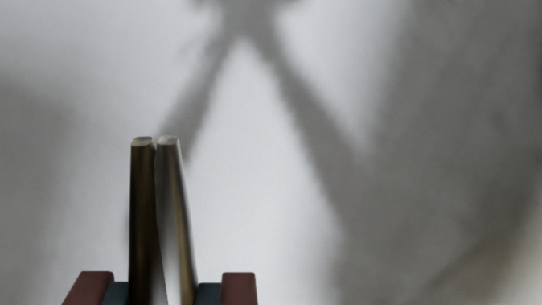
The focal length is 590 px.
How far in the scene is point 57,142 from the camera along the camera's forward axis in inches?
5.43

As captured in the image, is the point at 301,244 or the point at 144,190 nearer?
the point at 144,190

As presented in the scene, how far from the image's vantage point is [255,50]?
12.9 centimetres

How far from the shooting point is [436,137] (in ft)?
0.454

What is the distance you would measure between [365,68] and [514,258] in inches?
2.57

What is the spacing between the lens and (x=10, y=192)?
14.3 centimetres

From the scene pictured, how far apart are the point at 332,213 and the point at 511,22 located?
5.9 centimetres

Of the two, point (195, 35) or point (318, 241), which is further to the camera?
point (318, 241)

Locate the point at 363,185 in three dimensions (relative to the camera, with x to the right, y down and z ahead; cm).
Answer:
(2.2, 0.8, 14.3)

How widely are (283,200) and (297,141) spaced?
16 millimetres

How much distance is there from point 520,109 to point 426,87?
23mm

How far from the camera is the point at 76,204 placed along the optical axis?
145 millimetres

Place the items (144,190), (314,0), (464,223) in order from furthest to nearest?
(464,223)
(314,0)
(144,190)

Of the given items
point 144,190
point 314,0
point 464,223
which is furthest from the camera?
point 464,223

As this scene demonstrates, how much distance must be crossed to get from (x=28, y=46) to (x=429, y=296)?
0.116m

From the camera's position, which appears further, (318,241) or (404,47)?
(318,241)

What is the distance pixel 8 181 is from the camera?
0.465 feet

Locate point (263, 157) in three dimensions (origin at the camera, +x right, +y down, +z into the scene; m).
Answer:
(-0.002, 0.001, 0.140)

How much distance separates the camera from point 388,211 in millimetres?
146

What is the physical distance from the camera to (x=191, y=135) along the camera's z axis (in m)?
0.138

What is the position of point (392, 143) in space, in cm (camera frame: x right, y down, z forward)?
(2.9, -0.2, 13.9)

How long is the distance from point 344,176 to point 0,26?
0.084 m

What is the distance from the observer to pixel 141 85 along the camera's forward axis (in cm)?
13.2
